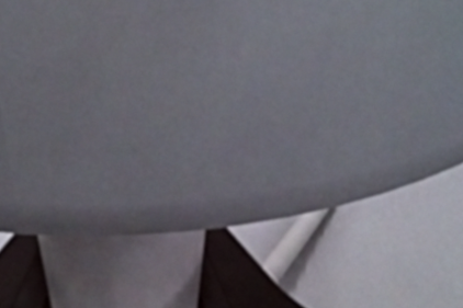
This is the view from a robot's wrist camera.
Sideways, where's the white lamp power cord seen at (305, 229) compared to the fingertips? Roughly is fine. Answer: Right by 6 cm.
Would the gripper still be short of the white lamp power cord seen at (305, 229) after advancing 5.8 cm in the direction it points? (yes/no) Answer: Yes.
